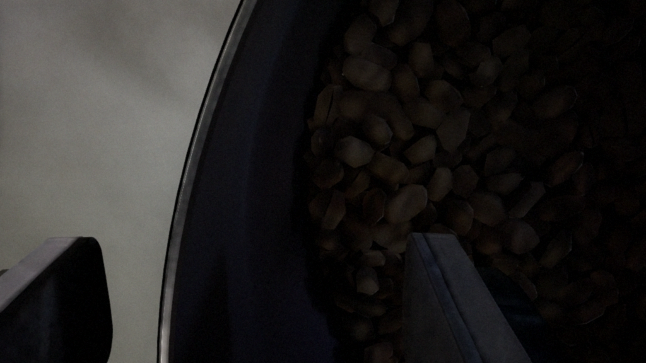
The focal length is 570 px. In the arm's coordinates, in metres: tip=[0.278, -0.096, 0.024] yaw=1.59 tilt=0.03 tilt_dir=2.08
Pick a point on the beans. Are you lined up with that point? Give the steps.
Beans: at (437, 135)
Spot straight below the gripper: (278, 172)
Gap right in the picture ≈ 0.044 m
Gap up in the picture ≈ 0.009 m
Picture right, in the arm's axes = (cos(yaw), sin(yaw)) = (cos(1.59), sin(1.59)) = (-0.019, 1.000)
Picture up, in the arm's axes = (-sin(yaw), cos(yaw)) = (-1.000, -0.019)
Move = gap right × picture right + gap up × picture up = 0.044 × (-0.019, 1.000) + 0.009 × (-1.000, -0.019) = (-0.010, 0.044) m
Goal = tip + move = (0.278, -0.096) + (-0.010, 0.044) = (0.268, -0.052) m
Distance to move = √((-0.010)² + 0.044²) = 0.045 m
Lined up (within 0.02 m)? 0.045 ≥ 0.02, so no
